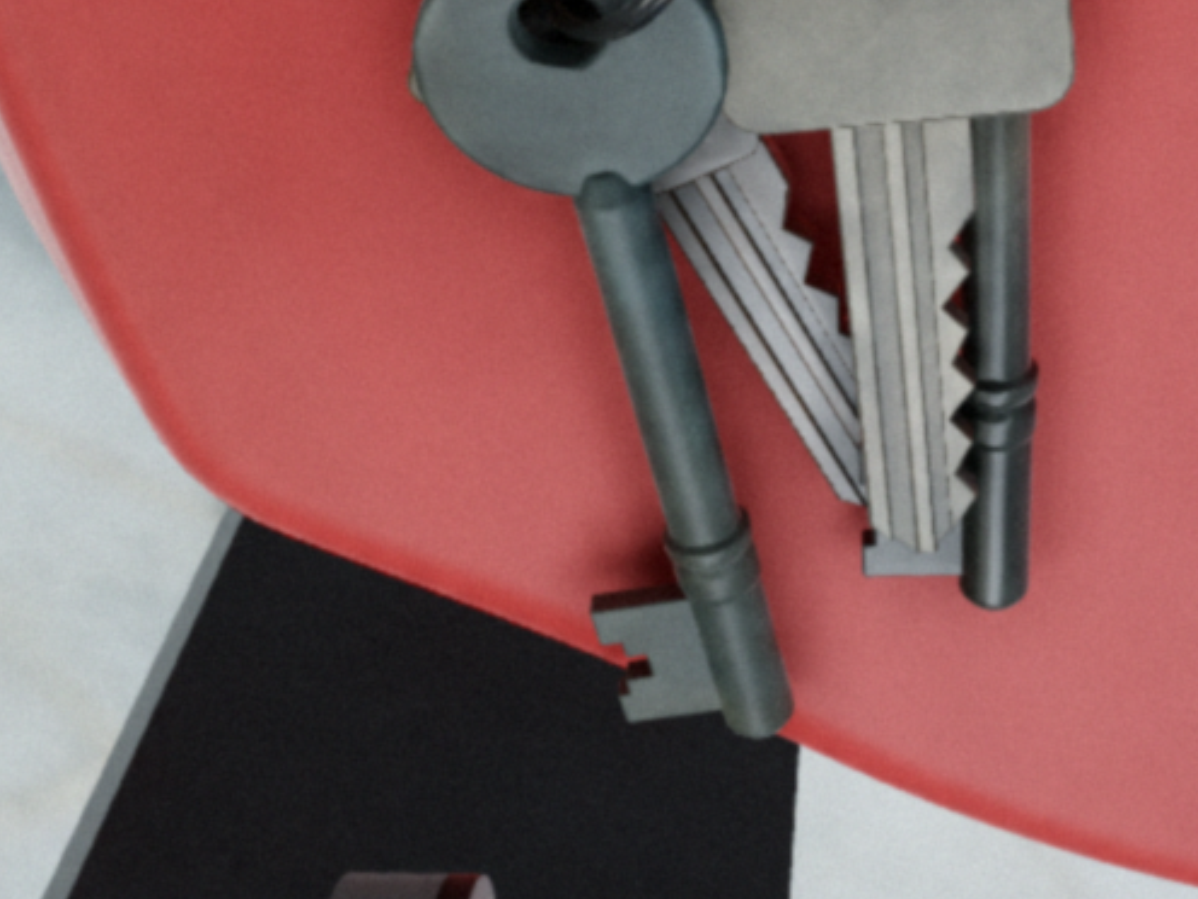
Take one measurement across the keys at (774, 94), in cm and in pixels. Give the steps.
True size ≈ 4.4 cm
Opposite edges: (413, 36), (1030, 136)
Size in pixels = √((1030 - 413)² + (136 - 36)²) = 625 px
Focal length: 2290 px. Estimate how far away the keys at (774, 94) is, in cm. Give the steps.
Distance = focal length · true size / size in pixels = 2290 · 4.4 / 625 = 16.1 cm
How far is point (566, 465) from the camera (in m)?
0.18
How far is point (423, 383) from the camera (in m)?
0.18
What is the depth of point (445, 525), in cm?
18.6
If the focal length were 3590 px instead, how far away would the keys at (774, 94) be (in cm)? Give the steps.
Distance = focal length · true size / size in pixels = 3590 · 4.4 / 625 = 25.3 cm
